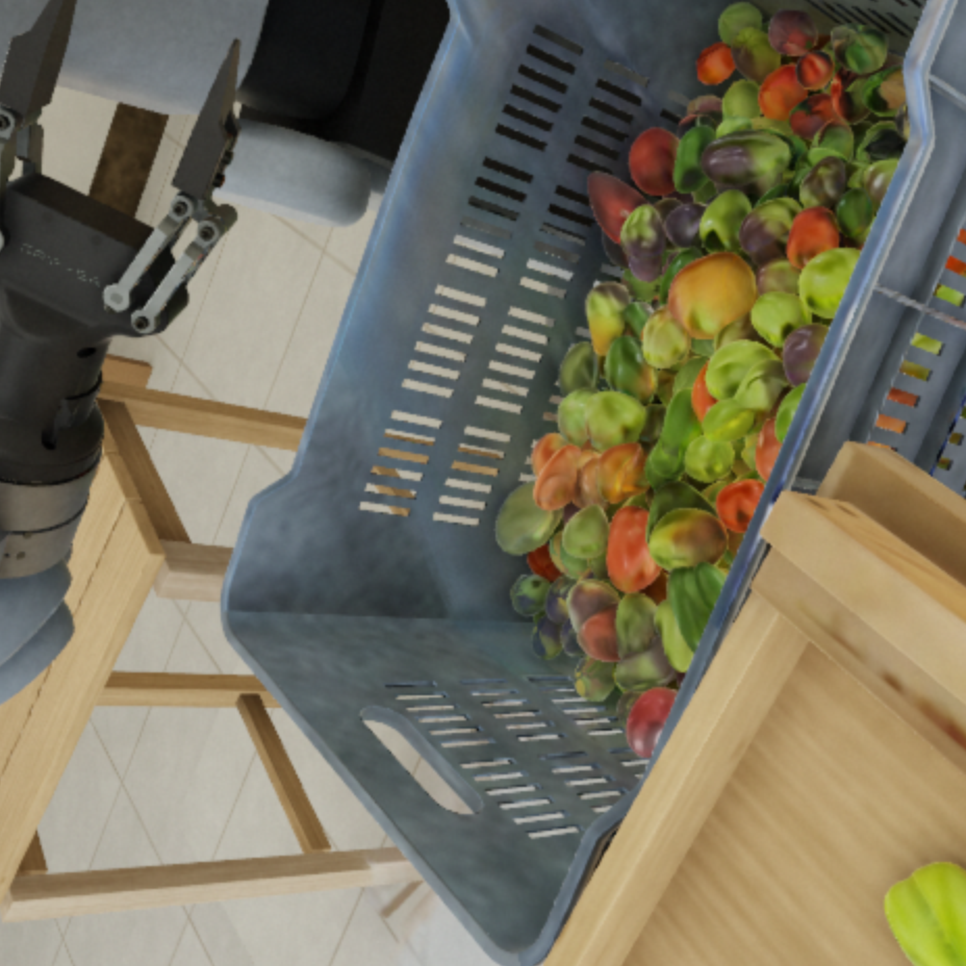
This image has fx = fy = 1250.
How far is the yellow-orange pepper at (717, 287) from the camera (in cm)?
84.3
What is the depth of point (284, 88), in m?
0.927
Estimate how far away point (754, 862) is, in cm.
53.5
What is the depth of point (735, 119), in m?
0.892
